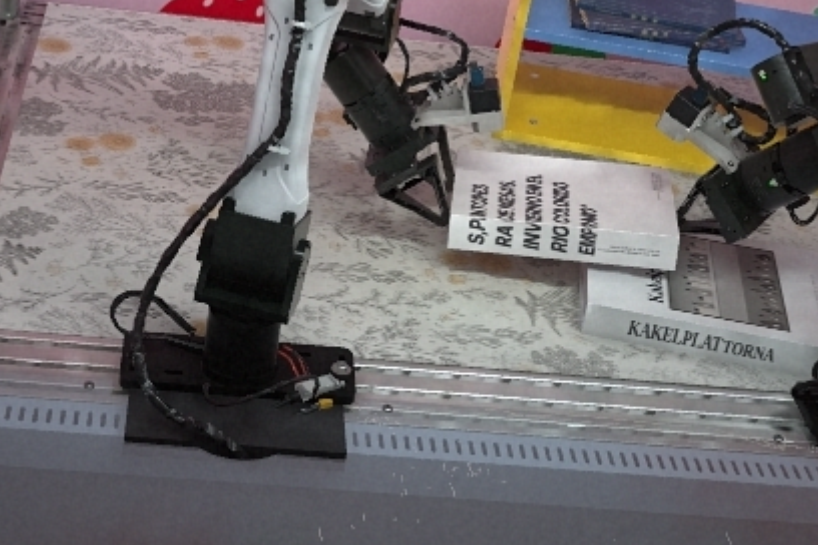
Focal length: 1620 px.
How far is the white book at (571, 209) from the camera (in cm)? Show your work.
True size ≈ 21.8 cm
Opposite edges: (453, 197), (677, 220)
Size in pixels = sqrt((677 - 453)^2 + (220 - 197)^2) = 225 px
Distance = focal length * true size / size in pixels = 1620 * 21.8 / 225 = 157.0 cm
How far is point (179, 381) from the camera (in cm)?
134.8
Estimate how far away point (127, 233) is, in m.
1.579
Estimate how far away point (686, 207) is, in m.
1.591
